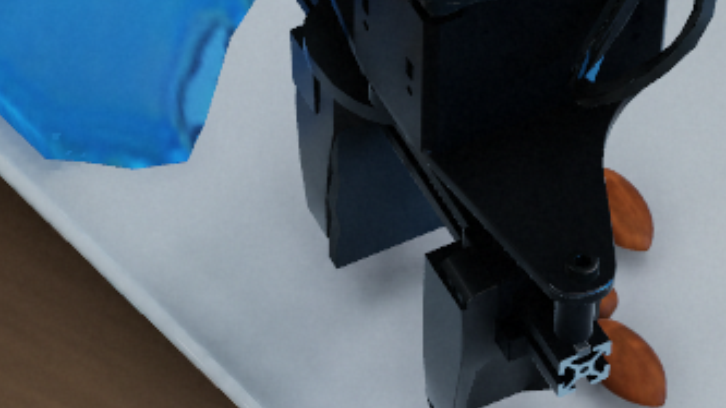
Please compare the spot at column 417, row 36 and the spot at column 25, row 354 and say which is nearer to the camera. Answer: spot at column 417, row 36
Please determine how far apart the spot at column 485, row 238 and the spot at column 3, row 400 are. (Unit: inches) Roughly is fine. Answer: 4
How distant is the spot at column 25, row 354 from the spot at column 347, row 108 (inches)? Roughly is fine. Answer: 3
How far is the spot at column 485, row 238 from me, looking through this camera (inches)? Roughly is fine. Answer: 23
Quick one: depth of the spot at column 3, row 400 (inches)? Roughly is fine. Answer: 26
